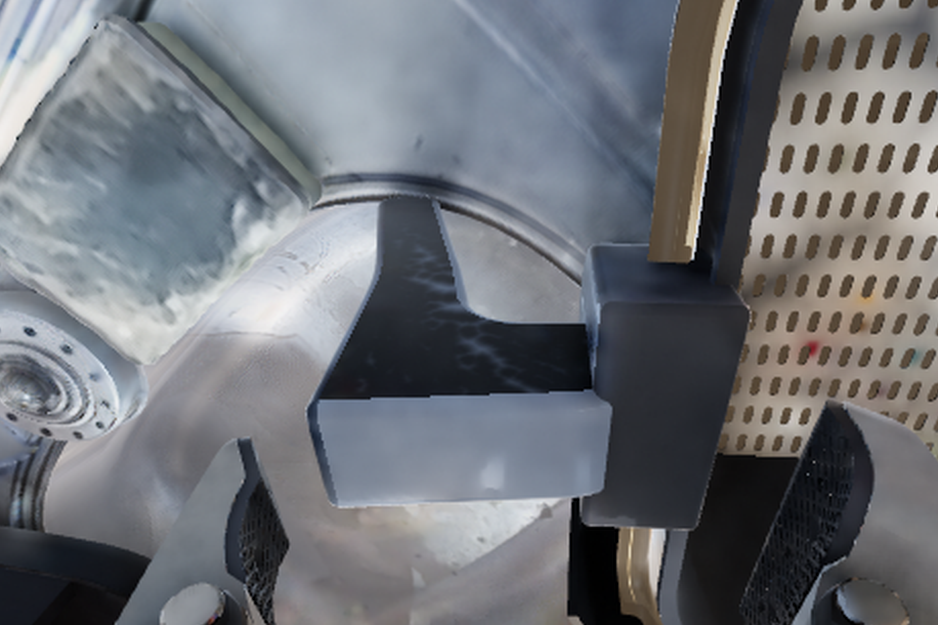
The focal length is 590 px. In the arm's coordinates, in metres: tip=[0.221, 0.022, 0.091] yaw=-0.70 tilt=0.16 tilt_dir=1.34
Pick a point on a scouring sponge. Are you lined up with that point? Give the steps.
Scouring sponge: at (109, 146)
Spot straight below the gripper: (532, 375)
Offset right in the picture: about -0.150 m
Offset up in the picture: about 0.042 m
Picture right, in the arm's axes = (cos(yaw), sin(yaw)) = (cos(-0.70), sin(-0.70)) = (0.765, -0.644)
Picture up, in the arm's axes = (-sin(yaw), cos(yaw)) = (0.644, 0.765)
Move = offset right * picture right + offset up * picture up = -0.150 * (0.765, -0.644) + 0.042 * (0.644, 0.765) = (-0.088, 0.129) m
Goal = tip + move = (0.221, 0.022) + (-0.088, 0.129) = (0.133, 0.151) m
Length of the move = sqrt((-0.088)^2 + 0.129^2) = 0.156 m
Lined up (within 0.02 m)? 0.156 >= 0.02, so no
